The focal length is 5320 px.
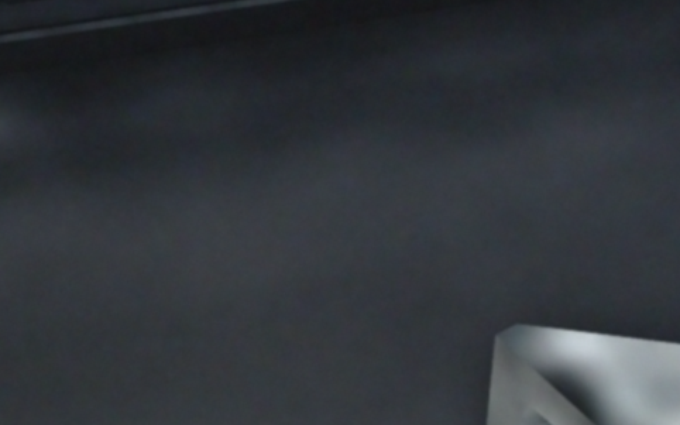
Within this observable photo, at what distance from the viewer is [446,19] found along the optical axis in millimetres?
746

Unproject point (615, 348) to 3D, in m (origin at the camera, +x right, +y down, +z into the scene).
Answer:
(0.035, 0.017, 0.671)

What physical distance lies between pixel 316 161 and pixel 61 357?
0.052m

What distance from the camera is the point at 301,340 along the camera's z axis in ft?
2.283

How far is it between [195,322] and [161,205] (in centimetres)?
2.3

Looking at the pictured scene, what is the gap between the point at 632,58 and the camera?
2.433ft

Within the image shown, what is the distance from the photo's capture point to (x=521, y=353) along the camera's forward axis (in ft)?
2.195

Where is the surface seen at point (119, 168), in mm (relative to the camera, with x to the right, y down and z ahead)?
(-30, -6, 719)

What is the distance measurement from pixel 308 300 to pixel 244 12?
0.053m

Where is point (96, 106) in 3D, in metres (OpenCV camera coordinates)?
(-0.033, -0.014, 0.728)

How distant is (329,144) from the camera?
2.378ft

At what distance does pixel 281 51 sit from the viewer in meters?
0.739

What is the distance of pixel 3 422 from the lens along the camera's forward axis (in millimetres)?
682

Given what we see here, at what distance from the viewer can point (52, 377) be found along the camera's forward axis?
2.259 ft

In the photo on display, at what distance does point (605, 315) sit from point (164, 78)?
7.4 centimetres

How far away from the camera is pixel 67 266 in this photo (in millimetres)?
704
